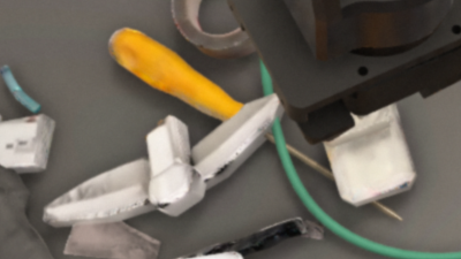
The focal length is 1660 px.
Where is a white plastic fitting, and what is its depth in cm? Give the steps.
Position in the image: (123, 195)
Endpoints: (91, 177), (105, 219)
Apparent size = sqrt((105 - 91)^2 + (219 - 177)^2) = 44 px
Actual size: about 2.5 cm
Distance from the camera = focal length * actual size / apparent size = 1660 * 2.5 / 44 = 94.3 cm
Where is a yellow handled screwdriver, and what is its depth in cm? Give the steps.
Position in the image: (153, 59)
Endpoints: (163, 91), (184, 61)
Apparent size = sqrt((184 - 163)^2 + (91 - 61)^2) = 37 px
Actual size: about 2.0 cm
Distance from the camera = focal length * actual size / apparent size = 1660 * 2.0 / 37 = 89.7 cm
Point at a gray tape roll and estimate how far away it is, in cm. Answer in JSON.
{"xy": [228, 50], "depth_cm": 90.9}
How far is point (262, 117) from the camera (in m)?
0.897
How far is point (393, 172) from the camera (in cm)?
86.7
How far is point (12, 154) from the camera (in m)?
0.930
